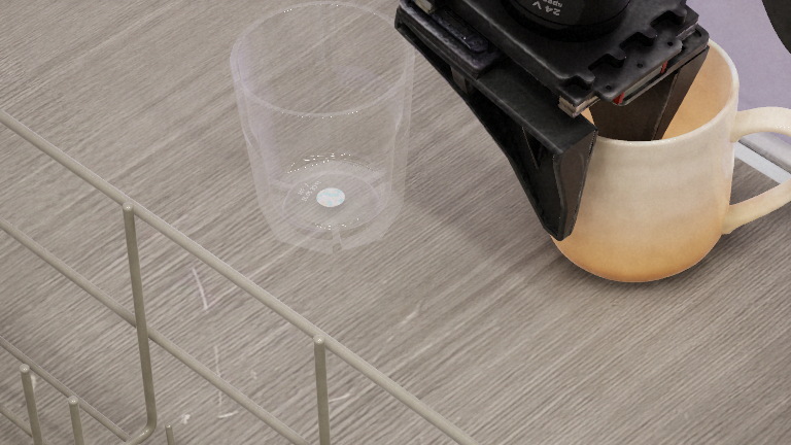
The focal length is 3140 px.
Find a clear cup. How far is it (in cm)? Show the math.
Position in the image: (307, 98)
Edges: (246, 142), (410, 109)
Size in pixels = √((410 − 246)² + (142 − 109)²) = 167 px
Physical size ≈ 7.6 cm
Depth = focal length × physical size ÷ size in pixels = 3140 × 7.6 ÷ 167 = 142.9 cm
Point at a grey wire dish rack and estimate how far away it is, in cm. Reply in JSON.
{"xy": [144, 434], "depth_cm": 130.6}
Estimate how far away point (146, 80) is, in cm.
154.2
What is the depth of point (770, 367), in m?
1.381
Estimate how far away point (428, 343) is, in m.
1.399
